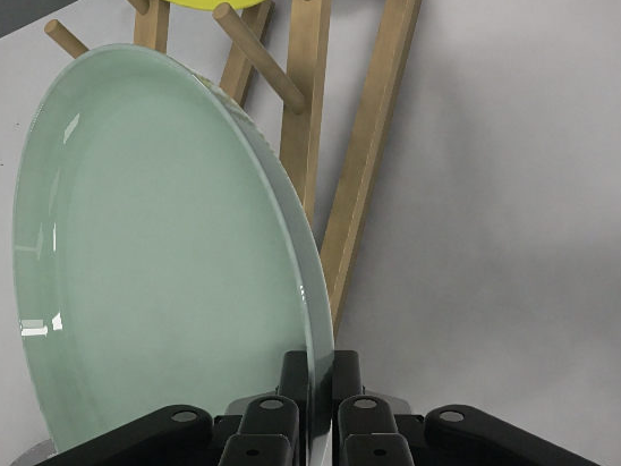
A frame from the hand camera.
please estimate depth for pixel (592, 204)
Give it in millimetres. 352 millimetres.
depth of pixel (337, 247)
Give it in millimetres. 401 millimetres.
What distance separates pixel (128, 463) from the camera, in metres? 0.139 metres.
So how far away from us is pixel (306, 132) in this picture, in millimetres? 359 millimetres.
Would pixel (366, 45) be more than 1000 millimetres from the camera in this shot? No.
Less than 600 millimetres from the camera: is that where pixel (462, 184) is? Yes.
